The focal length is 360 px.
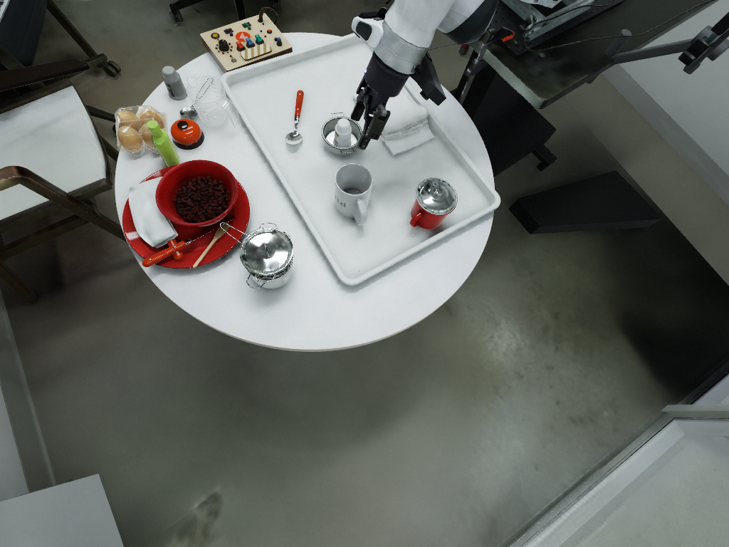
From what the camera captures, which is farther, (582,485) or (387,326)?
(582,485)

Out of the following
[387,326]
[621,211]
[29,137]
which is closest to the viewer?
[387,326]

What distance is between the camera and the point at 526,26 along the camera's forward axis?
0.92 meters

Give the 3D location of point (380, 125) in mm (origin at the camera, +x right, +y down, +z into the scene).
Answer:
(30, -275, 677)

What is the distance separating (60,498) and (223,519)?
472 millimetres

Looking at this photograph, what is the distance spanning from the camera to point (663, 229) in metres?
1.88

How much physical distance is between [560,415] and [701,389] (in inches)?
25.77

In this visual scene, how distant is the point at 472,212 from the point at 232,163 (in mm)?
590

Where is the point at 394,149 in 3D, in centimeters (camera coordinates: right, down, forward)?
(7.5, -31.4, 91.9)

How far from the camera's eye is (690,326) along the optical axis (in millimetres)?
1698

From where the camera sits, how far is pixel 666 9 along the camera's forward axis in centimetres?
105.9

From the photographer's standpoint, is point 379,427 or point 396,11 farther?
point 379,427

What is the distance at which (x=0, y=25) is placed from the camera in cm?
119.4

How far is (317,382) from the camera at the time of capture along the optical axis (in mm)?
1412

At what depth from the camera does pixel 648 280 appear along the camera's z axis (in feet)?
5.77

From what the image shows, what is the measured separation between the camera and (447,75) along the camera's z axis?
2.10 m

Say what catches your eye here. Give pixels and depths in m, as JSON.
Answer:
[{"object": "silver lid", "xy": [428, 191], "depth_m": 0.788}, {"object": "white printed mug", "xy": [347, 176], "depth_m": 0.819}, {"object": "clear measuring cup", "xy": [212, 104], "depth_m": 0.821}, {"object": "wooden busy board", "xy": [263, 40], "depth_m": 0.974}, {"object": "guest chair", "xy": [67, 175], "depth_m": 1.157}, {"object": "red bowl", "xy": [216, 172], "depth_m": 0.799}]

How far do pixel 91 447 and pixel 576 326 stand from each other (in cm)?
195.6
